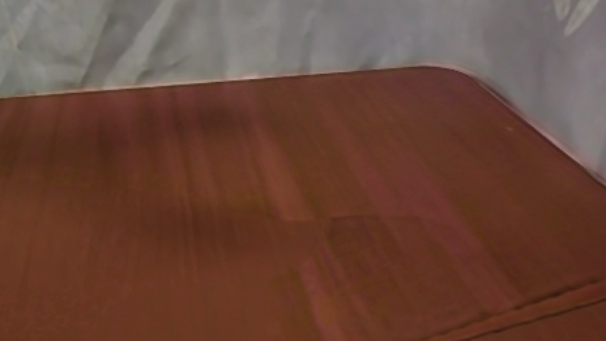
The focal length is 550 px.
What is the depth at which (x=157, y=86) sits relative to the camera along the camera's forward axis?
0.509 meters

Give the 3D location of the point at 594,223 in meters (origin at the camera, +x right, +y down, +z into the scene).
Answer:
(0.183, 0.035, 0.369)

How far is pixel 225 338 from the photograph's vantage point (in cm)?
26.6

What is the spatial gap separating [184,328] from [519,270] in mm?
192

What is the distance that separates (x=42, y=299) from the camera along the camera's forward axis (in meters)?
0.278

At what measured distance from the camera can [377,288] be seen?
30.4 cm

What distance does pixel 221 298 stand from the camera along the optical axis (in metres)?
0.289

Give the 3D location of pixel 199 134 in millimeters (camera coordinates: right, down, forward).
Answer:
(-85, -28, 437)

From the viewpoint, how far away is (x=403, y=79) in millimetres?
547

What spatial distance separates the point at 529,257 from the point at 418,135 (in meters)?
0.148

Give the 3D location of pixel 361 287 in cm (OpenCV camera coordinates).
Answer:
(3.1, 6.5, 30.4)

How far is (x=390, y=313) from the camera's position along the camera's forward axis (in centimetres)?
29.0

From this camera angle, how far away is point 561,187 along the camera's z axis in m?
0.402

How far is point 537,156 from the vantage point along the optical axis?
0.437 meters

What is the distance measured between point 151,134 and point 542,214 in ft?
0.948
